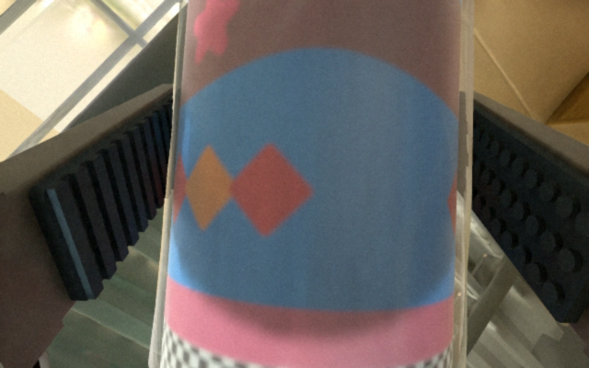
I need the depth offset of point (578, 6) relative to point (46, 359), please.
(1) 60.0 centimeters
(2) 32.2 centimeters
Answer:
2
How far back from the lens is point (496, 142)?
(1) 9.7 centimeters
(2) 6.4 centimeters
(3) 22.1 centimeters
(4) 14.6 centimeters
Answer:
2
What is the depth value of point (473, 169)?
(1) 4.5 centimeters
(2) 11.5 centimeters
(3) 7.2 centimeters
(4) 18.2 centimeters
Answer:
3
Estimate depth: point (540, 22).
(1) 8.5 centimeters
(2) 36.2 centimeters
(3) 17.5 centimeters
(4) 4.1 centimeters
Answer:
2
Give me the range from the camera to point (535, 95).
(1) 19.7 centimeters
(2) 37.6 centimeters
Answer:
2
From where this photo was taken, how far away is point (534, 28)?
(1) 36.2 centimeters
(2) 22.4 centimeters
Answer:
1
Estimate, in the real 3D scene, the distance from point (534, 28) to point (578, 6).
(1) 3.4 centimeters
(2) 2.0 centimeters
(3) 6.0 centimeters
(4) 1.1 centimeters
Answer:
3
